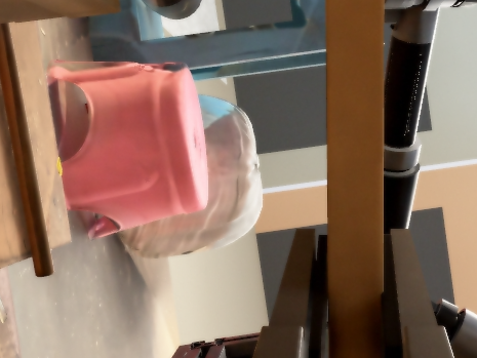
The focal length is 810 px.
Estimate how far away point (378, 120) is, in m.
0.14
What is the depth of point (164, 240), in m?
2.06
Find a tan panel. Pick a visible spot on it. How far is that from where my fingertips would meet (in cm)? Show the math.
Where the fingertips would meet: at (353, 258), depth ≈ 17.7 cm
Tan panel: at (360, 242), depth ≈ 14.8 cm
Ahead = object depth − fingertip depth = 14.8 − 17.7 = -2.9 cm
Right of the fingertips ≈ 0.1 cm
Down from the fingertips ≈ -0.5 cm
Total distance = √(ahead² + right² + down²) = √((-2.9)² + 0.1² + (-0.5)²) = 2.9 cm
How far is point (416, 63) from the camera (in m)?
0.65
